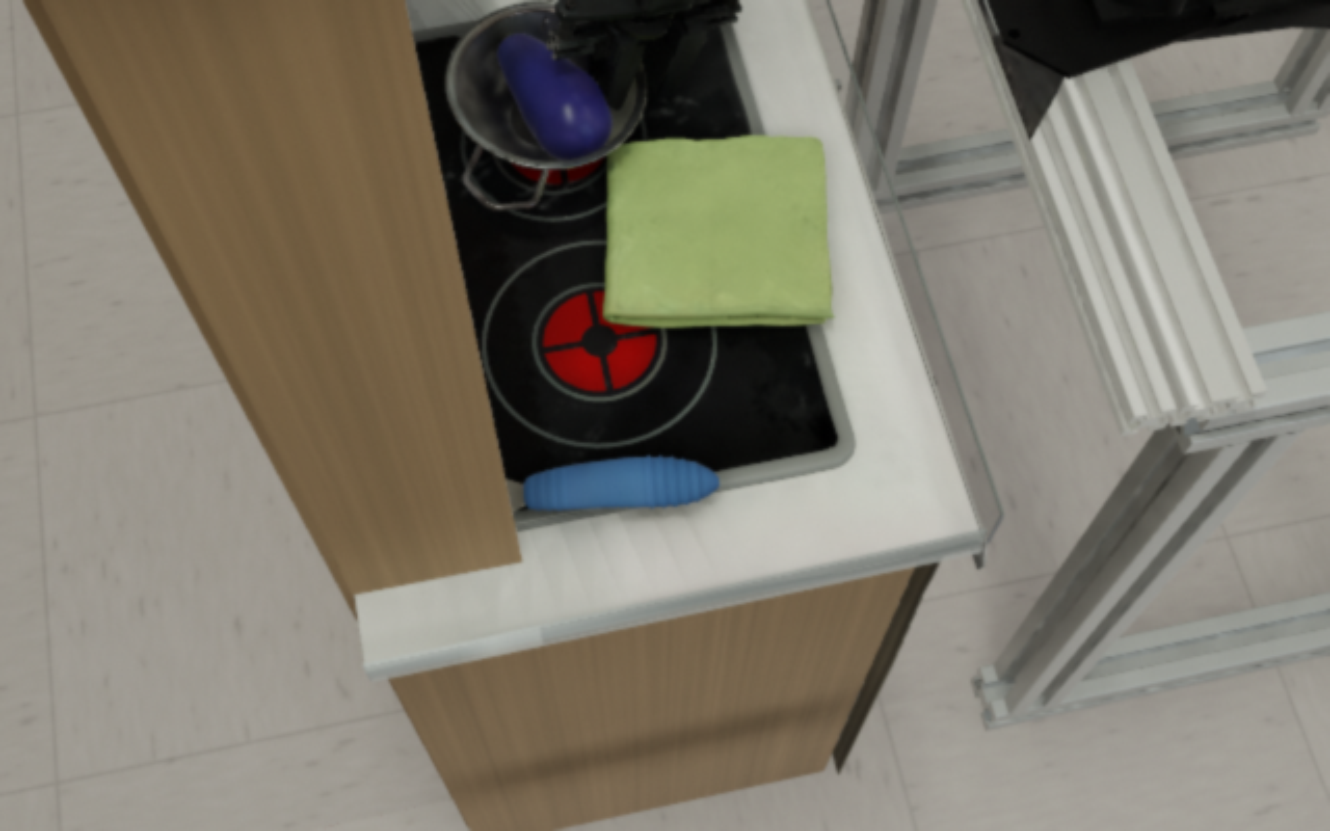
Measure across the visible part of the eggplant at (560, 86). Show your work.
True size ≈ 3.6 cm
Edges: (519, 107), (587, 73)
Size in the image = √((587 − 519)² + (107 − 73)²) = 76 px
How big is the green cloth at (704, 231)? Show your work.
True size ≈ 10.3 cm
Edges: (606, 233), (826, 229)
Size in the image = √((826 − 606)² + (233 − 229)²) = 220 px
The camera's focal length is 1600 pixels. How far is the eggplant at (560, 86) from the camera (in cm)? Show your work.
Distance = focal length × true size ÷ size in the image = 1600 × 3.6 ÷ 76 = 75.8 cm
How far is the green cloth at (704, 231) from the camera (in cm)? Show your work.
Distance = focal length × true size ÷ size in the image = 1600 × 10.3 ÷ 220 = 74.9 cm
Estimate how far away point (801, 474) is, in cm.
71.3
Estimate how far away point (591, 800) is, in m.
1.105
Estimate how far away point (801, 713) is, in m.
1.007
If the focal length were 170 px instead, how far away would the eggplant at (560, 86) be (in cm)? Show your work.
Distance = focal length × true size ÷ size in the image = 170 × 3.6 ÷ 76 = 8.1 cm
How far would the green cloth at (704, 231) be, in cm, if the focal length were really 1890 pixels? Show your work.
Distance = focal length × true size ÷ size in the image = 1890 × 10.3 ÷ 220 = 88.5 cm
